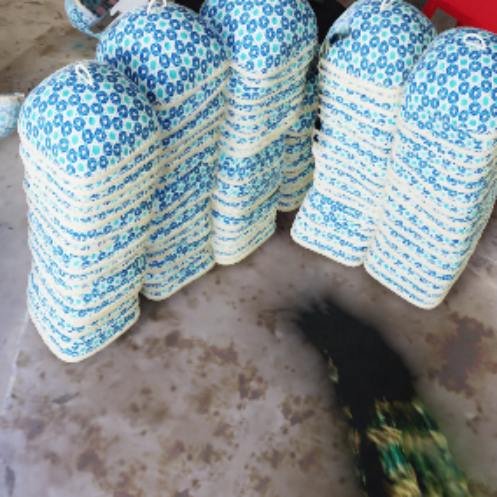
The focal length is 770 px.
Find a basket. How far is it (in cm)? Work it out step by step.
Position in the image: (177, 35)
Edge pixels: (120, 14), (202, 83)
Span in the image = √((202 - 120)² + (83 - 14)²) = 107 px
True span ≈ 20.8 cm
Distance = focal length × true span / span in the image = 770 × 20.8 / 107 = 149.7 cm
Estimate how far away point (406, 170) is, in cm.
169.0
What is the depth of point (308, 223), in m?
2.009
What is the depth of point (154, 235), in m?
1.724
